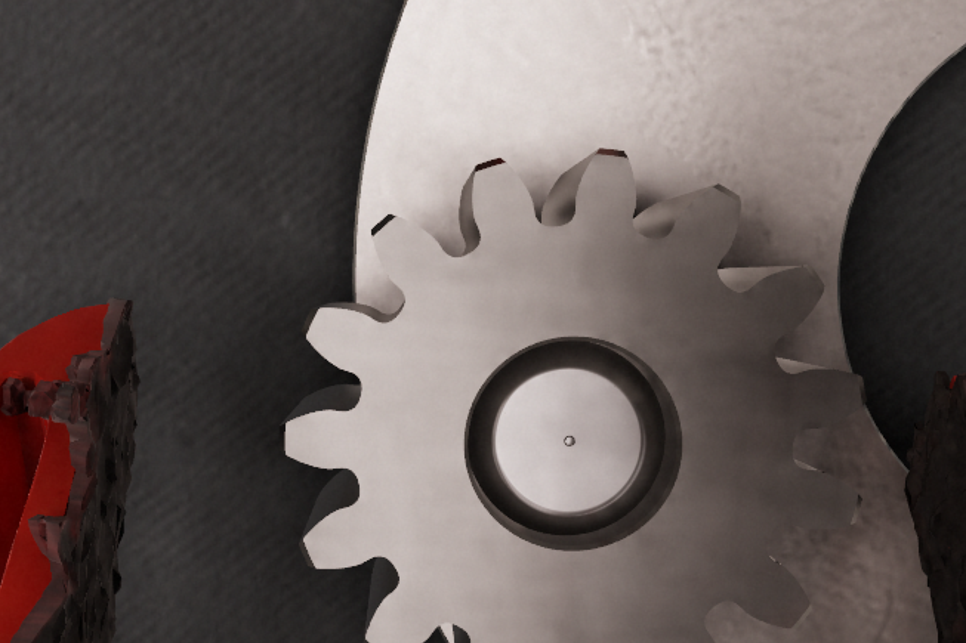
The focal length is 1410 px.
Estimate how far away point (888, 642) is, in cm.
12.8
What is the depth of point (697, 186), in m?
0.12
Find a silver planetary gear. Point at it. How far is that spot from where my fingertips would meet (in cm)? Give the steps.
Where the fingertips would meet: at (541, 382), depth ≈ 10.5 cm
Silver planetary gear: at (719, 454), depth ≈ 10.1 cm
Ahead = object depth − fingertip depth = 10.1 − 10.5 = -0.4 cm
Right of the fingertips ≈ 1.2 cm
Down from the fingertips ≈ 0.5 cm
Straight-line distance = √(ahead² + right² + down²) = √((-0.4)² + 1.2² + 0.5²) = 1.4 cm
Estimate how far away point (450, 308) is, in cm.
10.1
